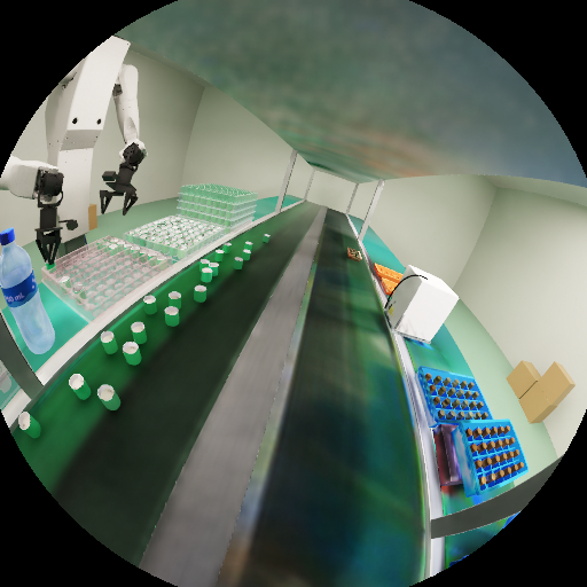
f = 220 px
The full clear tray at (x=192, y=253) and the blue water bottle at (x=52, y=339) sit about 19.9 in from each other.
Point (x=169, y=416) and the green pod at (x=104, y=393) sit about 4.3 in from each other.
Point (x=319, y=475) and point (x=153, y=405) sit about 11.0 in from each other.
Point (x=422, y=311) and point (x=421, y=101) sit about 21.5 in from each other.
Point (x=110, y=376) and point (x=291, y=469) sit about 13.2 in from each other.
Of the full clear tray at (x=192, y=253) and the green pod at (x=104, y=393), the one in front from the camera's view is the green pod.
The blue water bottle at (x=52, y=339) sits 8.6 in from the camera.
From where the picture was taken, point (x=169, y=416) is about 10.2 in away.
